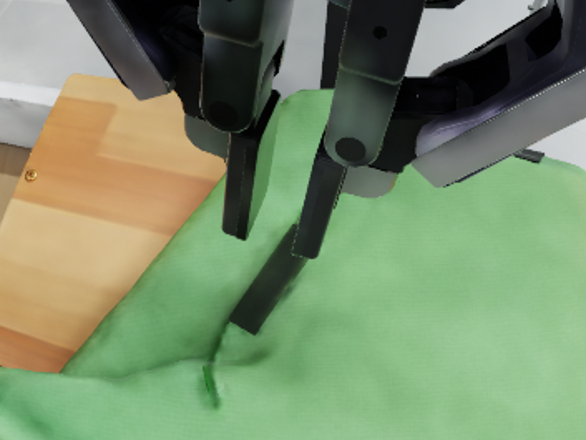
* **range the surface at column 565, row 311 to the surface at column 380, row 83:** 17.2cm
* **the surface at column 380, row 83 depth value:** 9.7cm
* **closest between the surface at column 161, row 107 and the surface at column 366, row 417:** the surface at column 366, row 417
